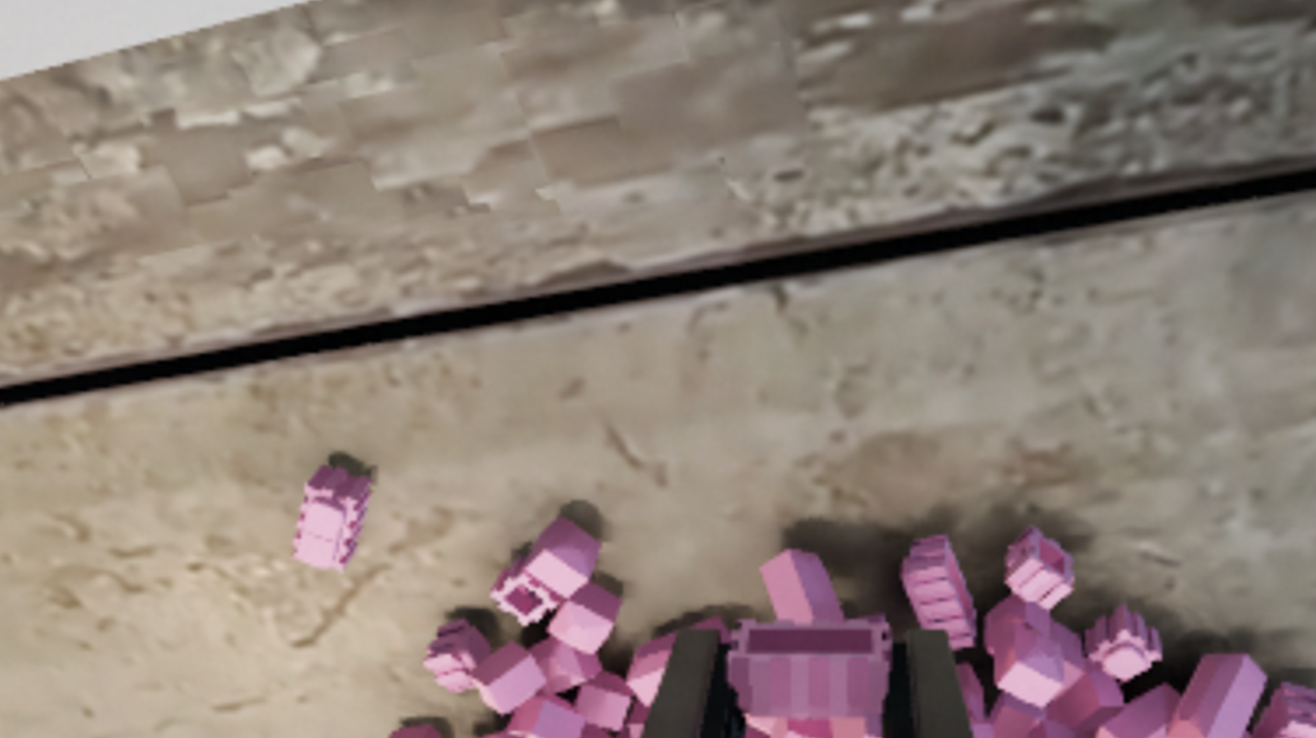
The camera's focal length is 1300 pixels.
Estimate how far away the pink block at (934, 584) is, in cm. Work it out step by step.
Physical size ≈ 1.7 cm
Edge pixels: (917, 540), (959, 646)
Size in pixels = √((959 − 917)² + (646 − 540)²) = 114 px
Depth = focal length × physical size / size in pixels = 1300 × 1.7 / 114 = 19.4 cm
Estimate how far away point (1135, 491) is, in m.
0.179
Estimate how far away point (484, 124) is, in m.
0.162
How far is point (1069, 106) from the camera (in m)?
0.153
